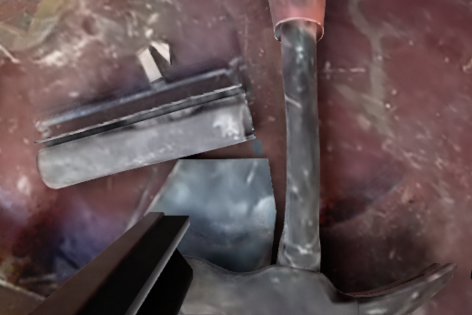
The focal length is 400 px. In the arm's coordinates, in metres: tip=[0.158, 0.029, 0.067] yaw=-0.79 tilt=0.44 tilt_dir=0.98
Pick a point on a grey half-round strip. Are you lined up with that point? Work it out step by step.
Grey half-round strip: at (124, 140)
Going straight down, the gripper lands at: (323, 239)
Gap right in the image: about -0.097 m
Gap up in the image: about 0.048 m
Image right, in the arm's axes = (cos(yaw), sin(yaw)) = (cos(-0.79), sin(-0.79)) = (0.704, -0.710)
Image up, in the arm's axes = (-sin(yaw), cos(yaw)) = (0.710, 0.704)
Move = gap right * image right + gap up * image up = -0.097 * (0.704, -0.710) + 0.048 * (0.710, 0.704) = (-0.034, 0.103) m
Goal = tip + move = (0.158, 0.029) + (-0.034, 0.103) = (0.124, 0.132) m
Length of the move = sqrt((-0.034)^2 + 0.103^2) = 0.108 m
Lined up (within 0.02 m)? 0.108 >= 0.02, so no
